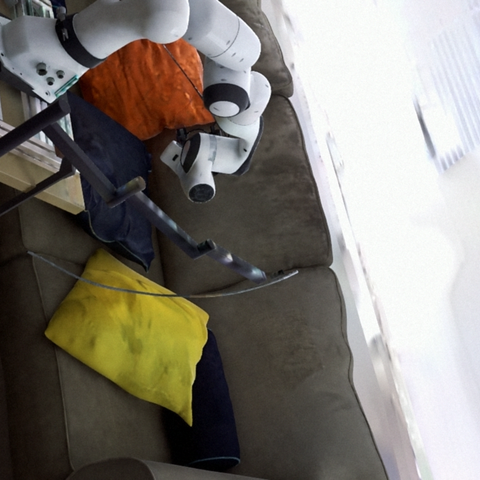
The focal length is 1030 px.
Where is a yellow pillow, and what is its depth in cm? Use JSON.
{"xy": [122, 345], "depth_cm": 245.9}
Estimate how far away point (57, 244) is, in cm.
264.8
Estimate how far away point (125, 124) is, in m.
2.98
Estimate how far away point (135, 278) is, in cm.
266.6
